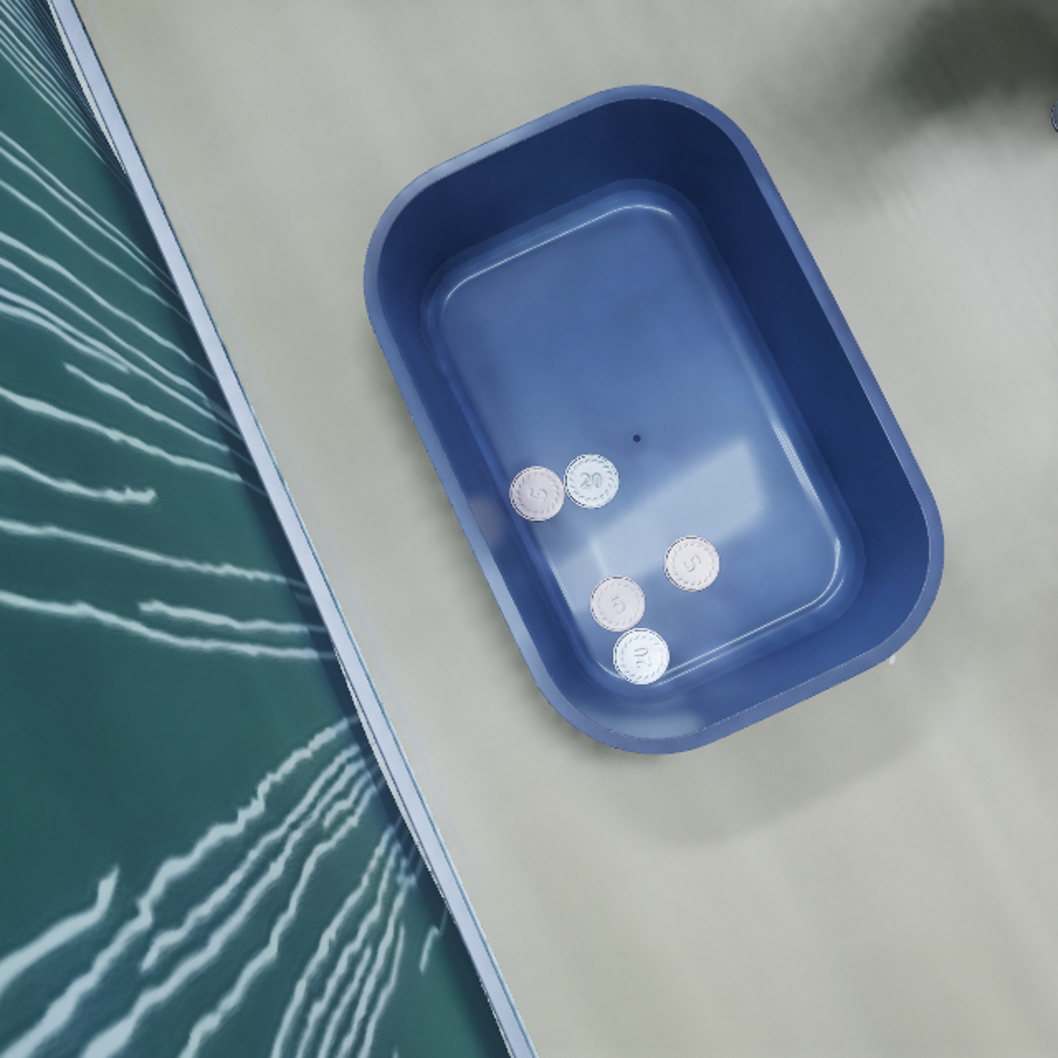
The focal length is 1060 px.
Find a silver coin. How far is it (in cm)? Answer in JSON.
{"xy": [645, 648], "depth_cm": 45.3}
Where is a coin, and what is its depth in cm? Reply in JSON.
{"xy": [539, 486], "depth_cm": 46.0}
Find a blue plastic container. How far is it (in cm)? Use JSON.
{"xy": [509, 306], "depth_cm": 47.2}
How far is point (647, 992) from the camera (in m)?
0.445
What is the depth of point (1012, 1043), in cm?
43.8
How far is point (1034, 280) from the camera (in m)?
0.470
